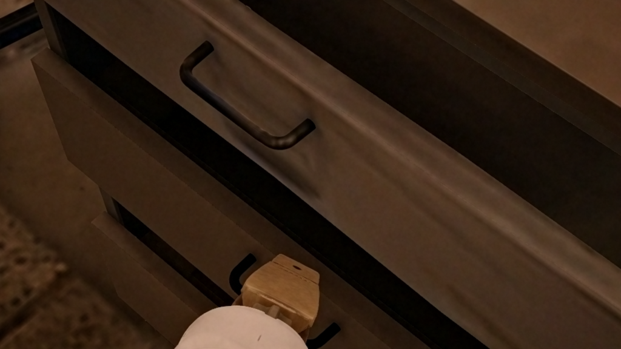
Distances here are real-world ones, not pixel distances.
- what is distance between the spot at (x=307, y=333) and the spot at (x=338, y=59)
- Approximately 0.218 m
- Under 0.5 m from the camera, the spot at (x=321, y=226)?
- No
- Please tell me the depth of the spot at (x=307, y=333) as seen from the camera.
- Approximately 0.794 m
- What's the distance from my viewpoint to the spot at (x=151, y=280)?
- Approximately 1.290 m
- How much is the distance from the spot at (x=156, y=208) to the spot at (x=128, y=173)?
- Approximately 0.037 m
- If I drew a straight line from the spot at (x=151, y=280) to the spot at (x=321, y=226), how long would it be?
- Approximately 0.227 m
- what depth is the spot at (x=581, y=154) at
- Approximately 0.865 m
